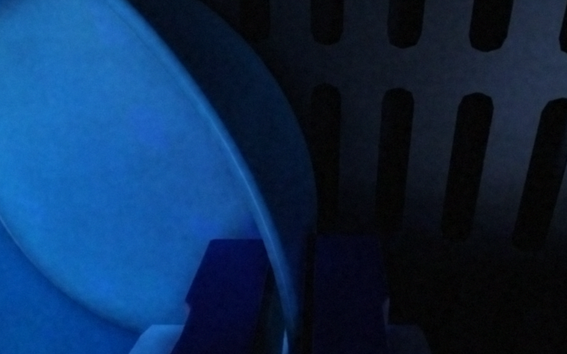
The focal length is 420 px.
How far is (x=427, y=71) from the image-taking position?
0.276ft

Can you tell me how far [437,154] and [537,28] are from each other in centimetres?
3.1

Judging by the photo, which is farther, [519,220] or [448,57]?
[519,220]

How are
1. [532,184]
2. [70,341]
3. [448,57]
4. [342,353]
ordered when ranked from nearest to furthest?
[342,353], [448,57], [532,184], [70,341]

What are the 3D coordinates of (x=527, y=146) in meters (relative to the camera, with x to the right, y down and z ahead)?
(0.051, -0.006, 0.083)

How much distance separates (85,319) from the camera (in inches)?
5.07

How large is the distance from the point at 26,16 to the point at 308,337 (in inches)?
3.77

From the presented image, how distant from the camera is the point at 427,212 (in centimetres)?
9.6

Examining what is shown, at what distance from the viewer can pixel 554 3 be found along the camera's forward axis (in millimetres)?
72

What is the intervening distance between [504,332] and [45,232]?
138 mm

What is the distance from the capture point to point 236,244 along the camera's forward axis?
0.223ft

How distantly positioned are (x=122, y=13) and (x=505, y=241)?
8.9 centimetres

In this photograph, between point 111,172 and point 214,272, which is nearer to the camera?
point 214,272

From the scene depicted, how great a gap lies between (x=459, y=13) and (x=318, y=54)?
0.096ft

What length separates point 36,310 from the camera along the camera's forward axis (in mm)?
126

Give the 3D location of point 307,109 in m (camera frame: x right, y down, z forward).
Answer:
(0.006, -0.015, 0.096)

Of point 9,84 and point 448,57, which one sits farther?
point 9,84

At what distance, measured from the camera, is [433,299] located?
126mm

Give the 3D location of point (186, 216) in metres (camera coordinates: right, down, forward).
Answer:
(-0.023, 0.010, 0.106)

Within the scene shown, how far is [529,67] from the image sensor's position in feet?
0.254

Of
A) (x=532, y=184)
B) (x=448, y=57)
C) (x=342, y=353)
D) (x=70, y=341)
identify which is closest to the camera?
(x=342, y=353)

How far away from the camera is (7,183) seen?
123 millimetres

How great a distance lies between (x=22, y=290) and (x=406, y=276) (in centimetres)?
10.8
